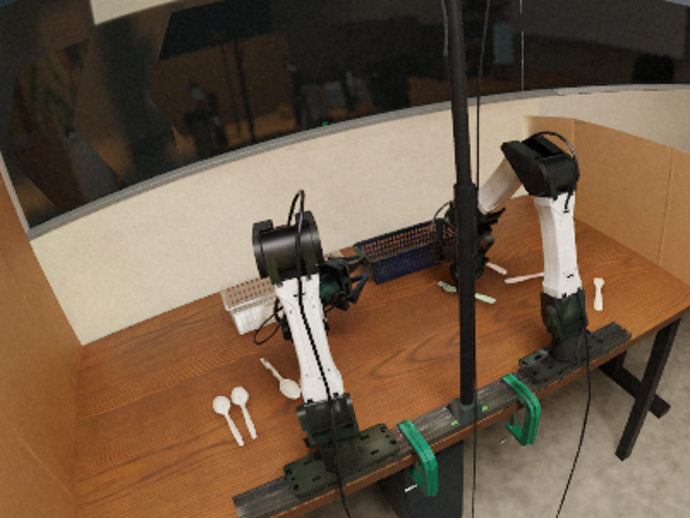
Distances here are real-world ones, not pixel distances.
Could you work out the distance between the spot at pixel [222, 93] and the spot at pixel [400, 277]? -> 0.70 m
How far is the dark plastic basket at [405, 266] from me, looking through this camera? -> 1.29 m
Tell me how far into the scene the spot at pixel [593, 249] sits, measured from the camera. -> 1.31 m
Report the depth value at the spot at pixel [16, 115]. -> 1.01 m
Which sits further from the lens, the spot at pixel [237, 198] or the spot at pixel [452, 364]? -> the spot at pixel [237, 198]
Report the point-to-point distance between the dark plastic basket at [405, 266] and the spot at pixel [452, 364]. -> 0.38 m
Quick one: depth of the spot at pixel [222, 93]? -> 1.21 m
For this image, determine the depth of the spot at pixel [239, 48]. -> 1.18 m
